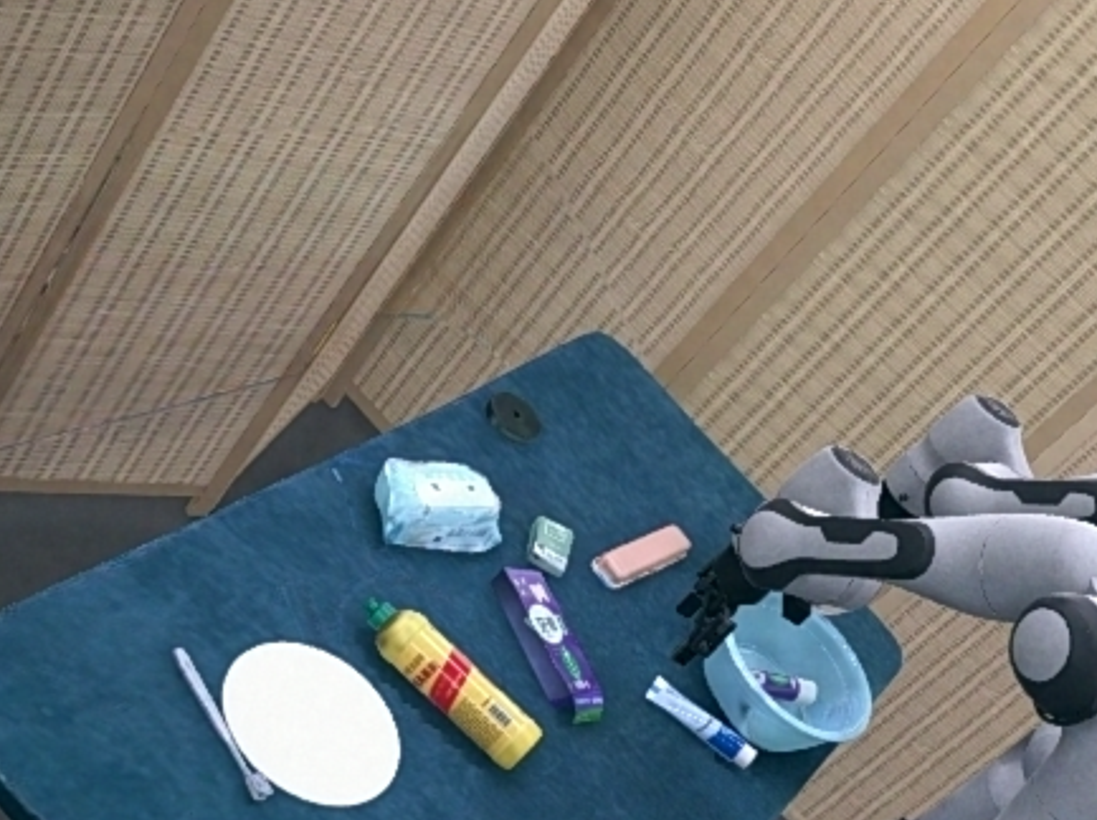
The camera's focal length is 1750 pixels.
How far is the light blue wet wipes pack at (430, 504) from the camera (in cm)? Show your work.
Physical span ≈ 15.2 cm
Edge pixels: (375, 500), (499, 511)
Apparent span = √((499 - 375)² + (511 - 500)²) = 124 px
Distance from the camera = focal length × physical span / apparent span = 1750 × 15.2 / 124 = 214.5 cm
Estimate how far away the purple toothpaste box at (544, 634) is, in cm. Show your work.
Physical span ≈ 21.8 cm
Edge pixels: (512, 569), (588, 721)
Apparent span = √((588 - 512)² + (721 - 569)²) = 170 px
Distance from the camera = focal length × physical span / apparent span = 1750 × 21.8 / 170 = 224.4 cm
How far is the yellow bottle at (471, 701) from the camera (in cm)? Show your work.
Physical span ≈ 21.6 cm
Edge pixels: (385, 620), (526, 753)
Apparent span = √((526 - 385)² + (753 - 620)²) = 194 px
Distance from the camera = focal length × physical span / apparent span = 1750 × 21.6 / 194 = 194.8 cm
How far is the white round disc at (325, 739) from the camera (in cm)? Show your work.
Physical span ≈ 20.4 cm
Edge pixels: (242, 655), (379, 793)
Apparent span = √((379 - 242)² + (793 - 655)²) = 194 px
Distance from the camera = focal length × physical span / apparent span = 1750 × 20.4 / 194 = 184.0 cm
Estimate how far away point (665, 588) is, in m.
2.42
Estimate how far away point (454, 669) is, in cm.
195.2
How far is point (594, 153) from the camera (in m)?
3.03
